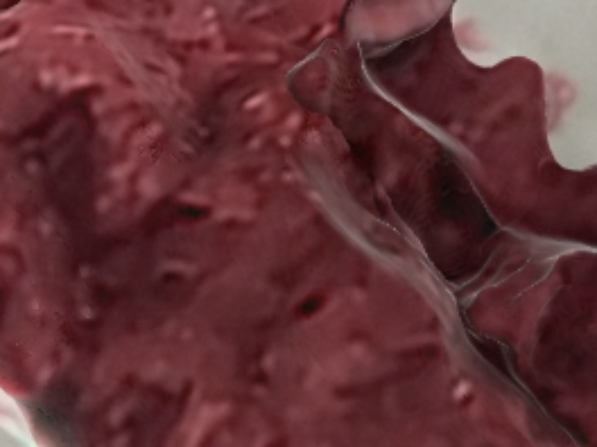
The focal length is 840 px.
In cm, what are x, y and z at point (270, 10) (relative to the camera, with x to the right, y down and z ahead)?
(-0.7, -5.3, 20.3)

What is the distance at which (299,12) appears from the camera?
198 millimetres

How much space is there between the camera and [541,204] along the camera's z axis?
215 millimetres

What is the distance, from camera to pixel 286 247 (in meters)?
0.176

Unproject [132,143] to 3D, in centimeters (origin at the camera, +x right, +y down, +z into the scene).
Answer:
(-3.4, -1.7, 17.5)

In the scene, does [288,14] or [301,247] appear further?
[288,14]

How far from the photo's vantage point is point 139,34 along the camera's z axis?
0.192m

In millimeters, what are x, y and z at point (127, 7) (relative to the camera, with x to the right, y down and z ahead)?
(-40, -50, 192)

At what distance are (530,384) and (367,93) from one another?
0.074 meters

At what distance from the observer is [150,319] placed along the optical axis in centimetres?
18.4

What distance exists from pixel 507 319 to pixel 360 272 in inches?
1.31

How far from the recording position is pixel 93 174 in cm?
17.9

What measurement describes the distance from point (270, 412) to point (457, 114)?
9.3cm

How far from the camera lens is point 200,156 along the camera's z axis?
0.186 meters

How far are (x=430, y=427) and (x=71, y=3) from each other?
4.58 inches

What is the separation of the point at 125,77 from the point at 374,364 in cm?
7.7

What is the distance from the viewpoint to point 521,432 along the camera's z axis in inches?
6.76

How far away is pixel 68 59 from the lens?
172 mm

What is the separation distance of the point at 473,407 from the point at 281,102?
2.99 inches
